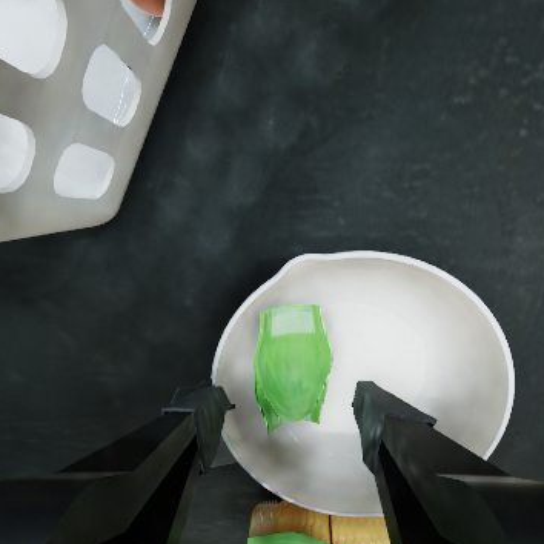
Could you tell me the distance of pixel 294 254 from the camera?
0.133 m

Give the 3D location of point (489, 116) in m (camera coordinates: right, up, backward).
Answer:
(0.087, 0.058, -0.120)

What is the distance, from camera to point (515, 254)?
0.402 feet

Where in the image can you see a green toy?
(289, 380)

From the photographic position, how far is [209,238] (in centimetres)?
13.7

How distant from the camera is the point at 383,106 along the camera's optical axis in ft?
0.407

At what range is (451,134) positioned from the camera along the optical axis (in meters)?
0.122

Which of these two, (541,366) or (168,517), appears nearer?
(168,517)

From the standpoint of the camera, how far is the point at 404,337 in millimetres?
126

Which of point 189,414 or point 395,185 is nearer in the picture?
point 189,414

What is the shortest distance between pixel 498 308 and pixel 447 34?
0.362 feet

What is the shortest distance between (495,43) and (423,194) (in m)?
0.056

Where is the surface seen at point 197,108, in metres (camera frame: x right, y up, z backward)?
(-0.028, 0.061, -0.133)

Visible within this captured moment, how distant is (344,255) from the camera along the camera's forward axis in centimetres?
9.8

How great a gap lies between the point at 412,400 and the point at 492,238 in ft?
0.266

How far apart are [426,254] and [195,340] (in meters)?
0.115

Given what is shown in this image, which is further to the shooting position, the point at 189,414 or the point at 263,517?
the point at 263,517

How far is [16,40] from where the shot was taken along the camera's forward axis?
0.131m
